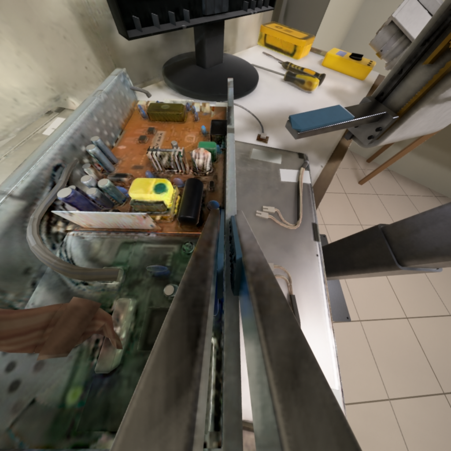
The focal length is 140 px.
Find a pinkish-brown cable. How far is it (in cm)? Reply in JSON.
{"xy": [41, 330], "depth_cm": 5.7}
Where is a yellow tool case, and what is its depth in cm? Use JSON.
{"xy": [271, 34], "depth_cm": 39.0}
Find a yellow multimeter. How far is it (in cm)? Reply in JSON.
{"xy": [340, 62], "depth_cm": 36.9}
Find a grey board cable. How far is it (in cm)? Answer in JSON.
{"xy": [49, 198], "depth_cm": 9.0}
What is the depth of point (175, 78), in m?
0.26
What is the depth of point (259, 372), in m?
0.02
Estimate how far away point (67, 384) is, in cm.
7.1
